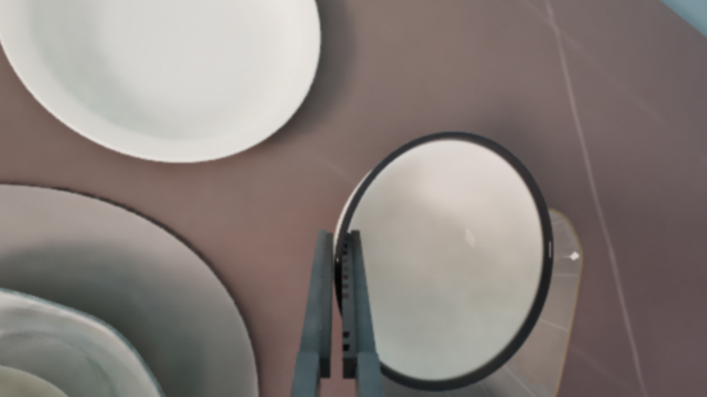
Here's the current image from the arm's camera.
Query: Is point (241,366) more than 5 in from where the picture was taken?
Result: yep
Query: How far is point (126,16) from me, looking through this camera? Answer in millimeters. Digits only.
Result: 219
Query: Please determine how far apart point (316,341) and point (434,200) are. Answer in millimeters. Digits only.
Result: 120
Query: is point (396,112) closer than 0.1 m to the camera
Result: nope
